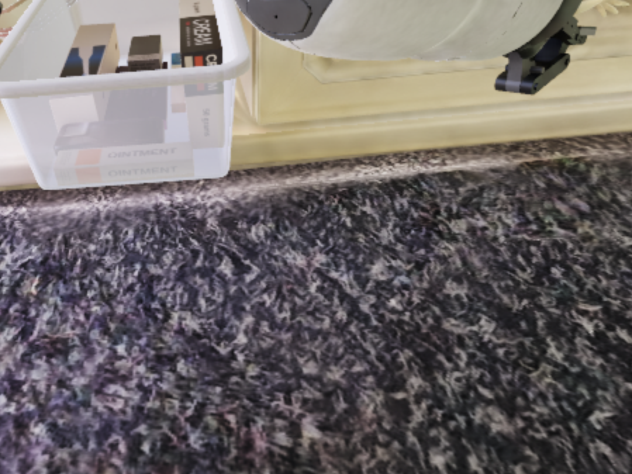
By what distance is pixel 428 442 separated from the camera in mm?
372

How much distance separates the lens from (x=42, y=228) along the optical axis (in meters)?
0.460

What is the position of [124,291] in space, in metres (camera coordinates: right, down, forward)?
(-0.177, 0.049, 0.421)

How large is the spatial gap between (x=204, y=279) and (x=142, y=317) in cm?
6.6

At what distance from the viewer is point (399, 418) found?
381mm

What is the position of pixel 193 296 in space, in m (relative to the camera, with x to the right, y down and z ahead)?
(-0.115, 0.050, 0.428)

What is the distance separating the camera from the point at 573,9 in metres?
0.323

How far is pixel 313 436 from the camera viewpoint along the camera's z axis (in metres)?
0.359

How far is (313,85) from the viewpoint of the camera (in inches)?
18.75

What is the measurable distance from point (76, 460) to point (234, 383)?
120 millimetres

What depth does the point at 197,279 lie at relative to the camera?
44.2 cm

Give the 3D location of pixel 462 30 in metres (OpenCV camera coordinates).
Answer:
(0.064, -0.101, 0.251)

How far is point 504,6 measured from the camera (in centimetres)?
25.2

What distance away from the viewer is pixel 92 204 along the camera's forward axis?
49.3 centimetres
